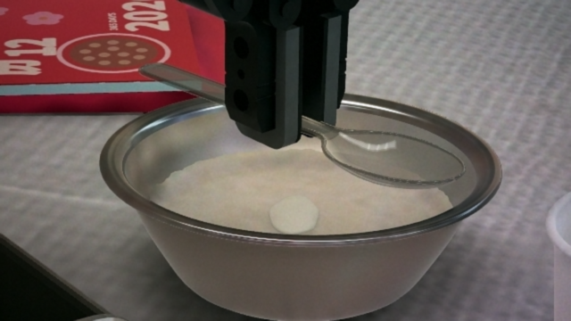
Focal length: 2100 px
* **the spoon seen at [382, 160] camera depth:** 59.3 cm.
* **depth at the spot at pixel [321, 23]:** 59.4 cm.
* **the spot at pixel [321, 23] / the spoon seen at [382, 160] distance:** 4.2 cm.
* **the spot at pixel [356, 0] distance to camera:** 59.8 cm.
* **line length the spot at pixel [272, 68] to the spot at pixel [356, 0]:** 3.2 cm.
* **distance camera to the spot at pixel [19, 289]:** 60.0 cm.
